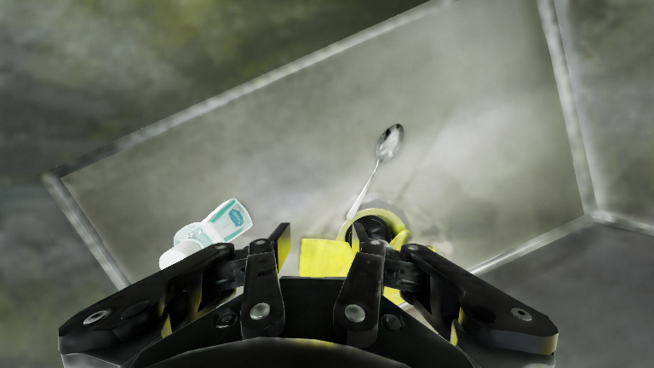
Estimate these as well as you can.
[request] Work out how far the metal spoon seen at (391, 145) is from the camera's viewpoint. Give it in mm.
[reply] Roughly 271 mm.
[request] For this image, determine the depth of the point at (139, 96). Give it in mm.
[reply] Roughly 184 mm.
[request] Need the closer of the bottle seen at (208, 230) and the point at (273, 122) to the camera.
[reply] The bottle seen at (208, 230).
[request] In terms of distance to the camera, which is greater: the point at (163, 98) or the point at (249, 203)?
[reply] The point at (249, 203).
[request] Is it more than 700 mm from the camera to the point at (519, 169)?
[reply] No.
